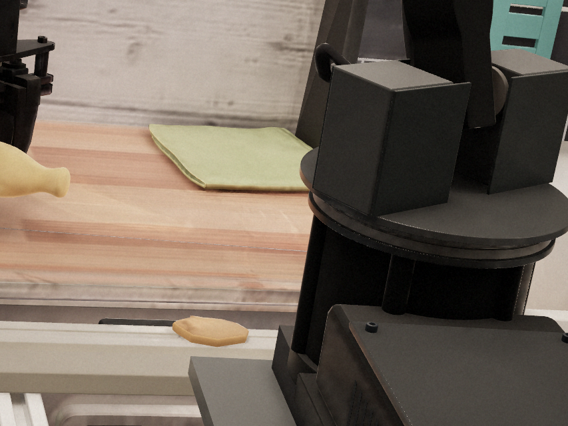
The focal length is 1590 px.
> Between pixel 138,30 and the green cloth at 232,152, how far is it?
~9.9 cm
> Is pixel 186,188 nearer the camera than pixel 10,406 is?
No.
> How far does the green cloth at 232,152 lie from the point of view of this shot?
Roughly 100.4 cm.
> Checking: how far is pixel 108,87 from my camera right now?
About 102.3 cm from the camera.
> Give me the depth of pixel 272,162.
Pixel 272,162 sits about 99.8 cm away.
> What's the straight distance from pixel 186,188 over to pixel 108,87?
About 11.8 cm, straight-line.
